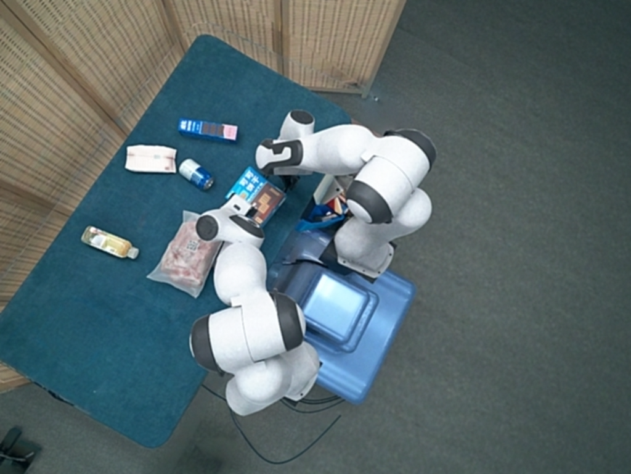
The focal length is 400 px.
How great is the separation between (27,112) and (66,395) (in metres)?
0.994

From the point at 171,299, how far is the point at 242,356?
29.67 inches

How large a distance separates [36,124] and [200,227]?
3.097 ft

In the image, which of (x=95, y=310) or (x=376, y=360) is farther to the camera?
(x=376, y=360)

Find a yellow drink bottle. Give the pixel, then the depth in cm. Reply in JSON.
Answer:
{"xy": [121, 249], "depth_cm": 133.4}

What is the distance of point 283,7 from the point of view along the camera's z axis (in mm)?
1666

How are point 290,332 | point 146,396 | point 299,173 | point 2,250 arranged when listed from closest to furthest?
1. point 290,332
2. point 299,173
3. point 146,396
4. point 2,250

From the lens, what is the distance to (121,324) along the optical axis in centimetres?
134.6

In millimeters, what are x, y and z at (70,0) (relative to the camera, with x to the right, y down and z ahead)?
(-821, -790, 1325)

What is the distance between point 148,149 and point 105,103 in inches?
20.34

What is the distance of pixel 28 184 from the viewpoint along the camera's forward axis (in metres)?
1.594

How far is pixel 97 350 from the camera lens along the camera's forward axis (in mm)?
1325

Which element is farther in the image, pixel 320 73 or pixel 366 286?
pixel 320 73

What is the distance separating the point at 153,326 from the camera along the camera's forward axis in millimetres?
1354

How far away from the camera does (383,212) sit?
0.770 m

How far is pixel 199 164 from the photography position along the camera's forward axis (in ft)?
4.822

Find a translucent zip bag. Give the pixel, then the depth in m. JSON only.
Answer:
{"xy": [182, 265], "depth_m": 1.319}

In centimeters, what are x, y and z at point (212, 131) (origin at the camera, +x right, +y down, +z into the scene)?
(-37.8, -38.4, 144.6)

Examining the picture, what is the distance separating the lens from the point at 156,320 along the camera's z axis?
1358 millimetres
